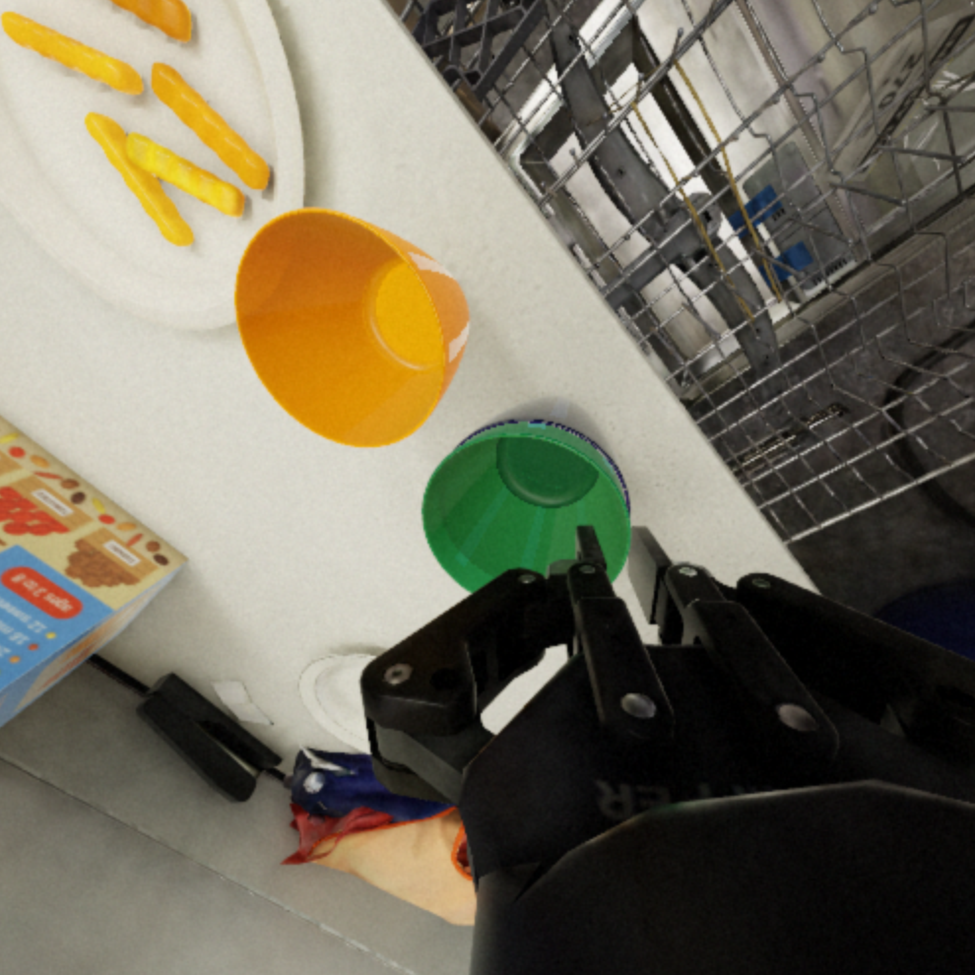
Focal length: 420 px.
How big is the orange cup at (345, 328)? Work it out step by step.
Physical size: about 8.0 cm
Edge pixels: (236, 274), (450, 381)
Size in the image = sqrt((450 - 236)^2 + (381 - 274)^2) = 239 px
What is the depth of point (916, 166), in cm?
61.5
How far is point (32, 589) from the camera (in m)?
0.27
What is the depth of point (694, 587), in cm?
11.5
